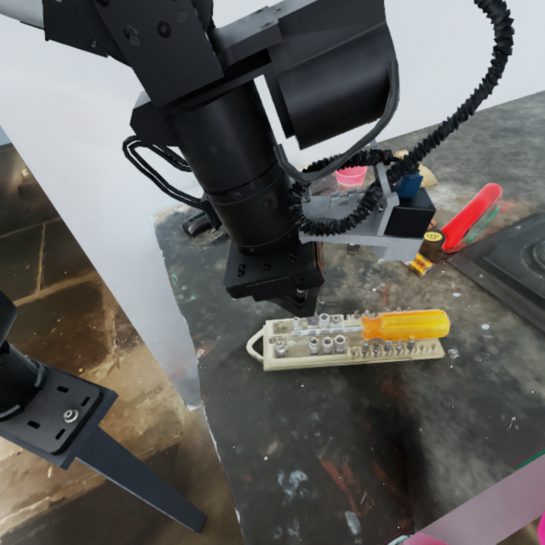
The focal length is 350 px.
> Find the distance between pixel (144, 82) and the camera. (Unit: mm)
153
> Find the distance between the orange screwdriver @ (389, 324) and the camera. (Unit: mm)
365
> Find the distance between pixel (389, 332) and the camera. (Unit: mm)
364
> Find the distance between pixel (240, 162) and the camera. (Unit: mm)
197
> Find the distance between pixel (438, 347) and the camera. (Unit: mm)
361
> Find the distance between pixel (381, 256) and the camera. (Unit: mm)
254
